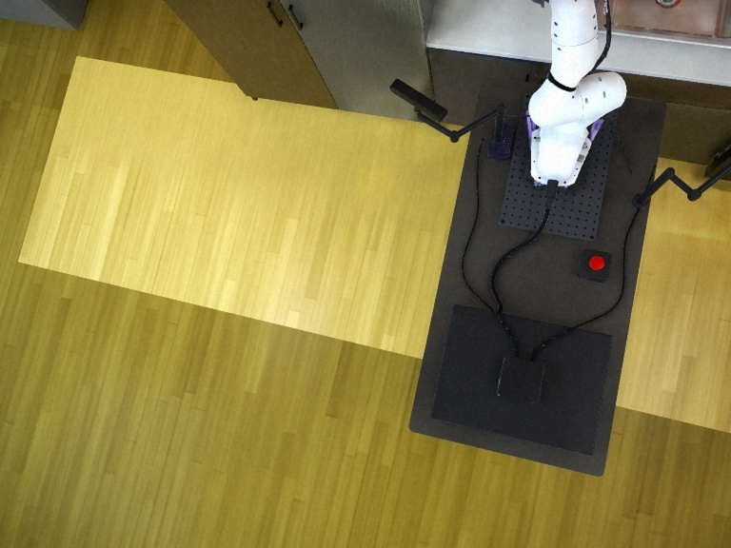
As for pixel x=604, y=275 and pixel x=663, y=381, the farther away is pixel x=663, y=381.
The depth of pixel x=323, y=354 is 308cm.
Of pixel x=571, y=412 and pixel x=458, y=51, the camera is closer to pixel x=571, y=412.
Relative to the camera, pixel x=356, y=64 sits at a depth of 255cm.
